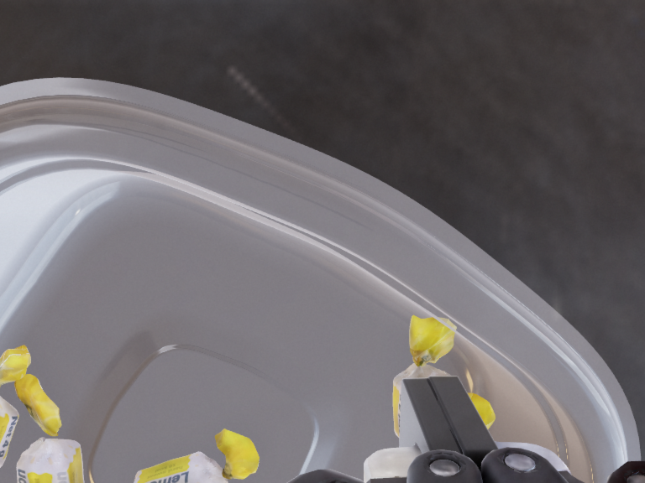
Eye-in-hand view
Input: Find out if the point at (x=630, y=21) is farther than 9.3cm from the camera
Return a boolean.
Output: True
Input: Based on this photo, what's the distance between the point at (x=196, y=14) and the point at (x=376, y=146)?
Output: 5cm
Input: Range to the point at (x=464, y=198)?
Output: 20cm
Input: the depth at the point at (x=196, y=14)?
Output: 19cm
